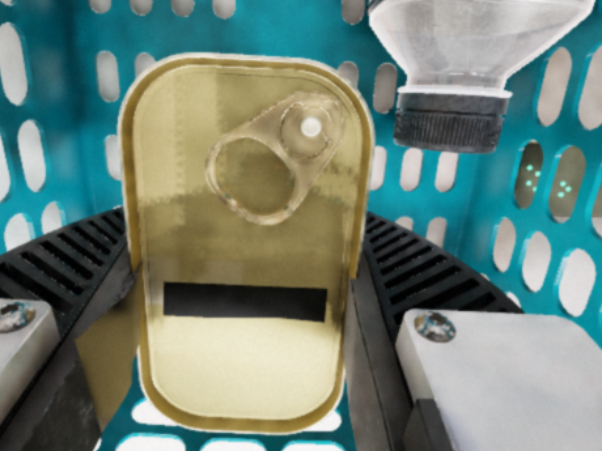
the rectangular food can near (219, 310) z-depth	4 in
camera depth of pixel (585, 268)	9 in
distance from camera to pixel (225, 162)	3 in
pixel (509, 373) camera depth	2 in
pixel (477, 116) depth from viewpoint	5 in
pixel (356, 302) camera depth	3 in
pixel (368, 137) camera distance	3 in
